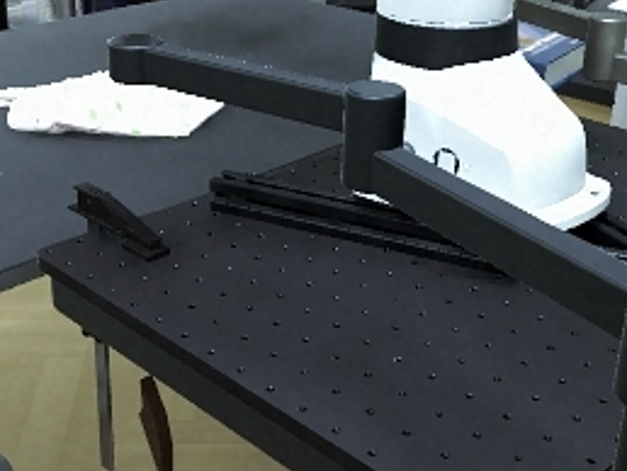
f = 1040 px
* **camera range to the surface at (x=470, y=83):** 807 millimetres
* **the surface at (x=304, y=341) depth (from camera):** 726 millimetres
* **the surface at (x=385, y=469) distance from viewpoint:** 594 millimetres
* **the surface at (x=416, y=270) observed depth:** 826 millimetres
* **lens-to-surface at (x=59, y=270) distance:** 813 millimetres
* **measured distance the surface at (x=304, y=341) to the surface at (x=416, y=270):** 141 millimetres
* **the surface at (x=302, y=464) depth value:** 648 millimetres
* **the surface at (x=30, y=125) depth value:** 1148 millimetres
